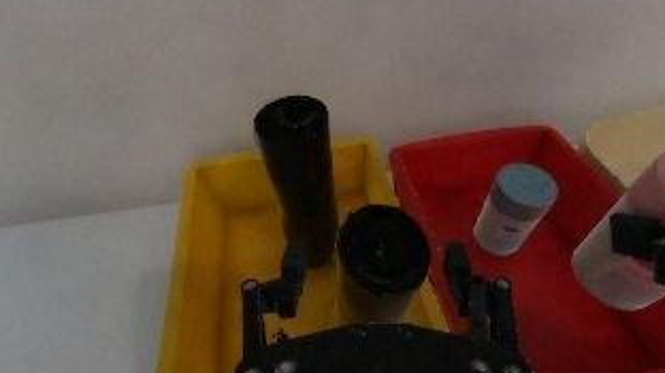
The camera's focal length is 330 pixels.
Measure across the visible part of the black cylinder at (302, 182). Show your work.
Physical size ≈ 4.3 cm
Edges: (272, 185), (334, 179)
Size in pixels = √((334 − 272)² + (185 − 179)²) = 62 px
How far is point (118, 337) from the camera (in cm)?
28.0
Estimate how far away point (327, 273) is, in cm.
31.4
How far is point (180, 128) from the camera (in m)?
0.307
